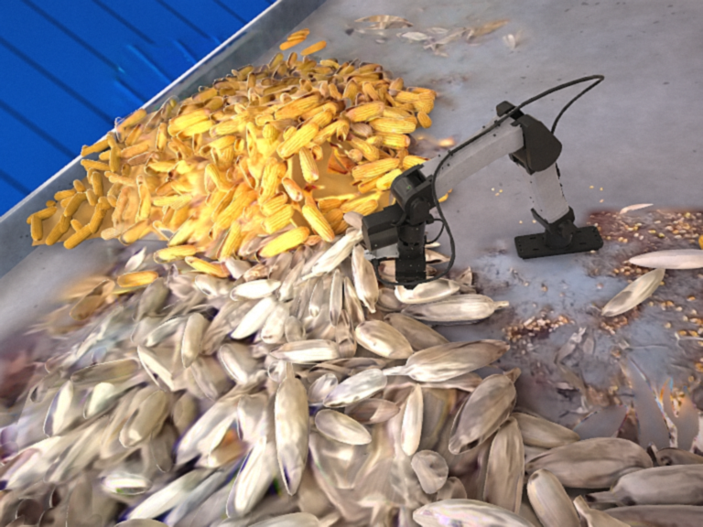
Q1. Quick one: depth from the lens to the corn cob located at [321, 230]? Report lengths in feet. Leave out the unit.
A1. 4.0

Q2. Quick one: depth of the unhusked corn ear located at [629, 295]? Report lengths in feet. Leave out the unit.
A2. 2.6

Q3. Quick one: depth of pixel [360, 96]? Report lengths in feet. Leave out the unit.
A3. 5.2

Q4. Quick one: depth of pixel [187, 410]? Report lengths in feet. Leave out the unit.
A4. 3.3

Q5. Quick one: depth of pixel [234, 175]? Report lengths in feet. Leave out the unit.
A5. 4.7

